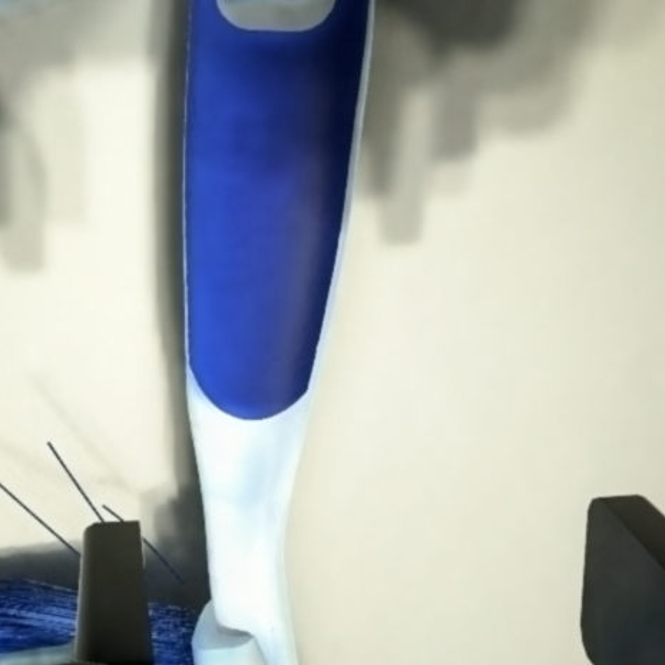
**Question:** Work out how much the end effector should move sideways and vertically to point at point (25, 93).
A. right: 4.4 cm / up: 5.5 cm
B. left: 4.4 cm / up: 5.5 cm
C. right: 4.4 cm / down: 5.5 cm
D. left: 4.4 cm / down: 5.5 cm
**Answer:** B

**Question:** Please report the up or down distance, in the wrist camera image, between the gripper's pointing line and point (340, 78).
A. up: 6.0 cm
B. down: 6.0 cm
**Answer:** A

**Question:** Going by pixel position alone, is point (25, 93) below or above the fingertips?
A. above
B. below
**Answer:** A

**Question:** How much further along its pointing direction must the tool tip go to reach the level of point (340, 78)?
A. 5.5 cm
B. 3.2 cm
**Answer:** B

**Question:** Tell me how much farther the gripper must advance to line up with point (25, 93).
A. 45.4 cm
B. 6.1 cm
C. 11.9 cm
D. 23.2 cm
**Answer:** B

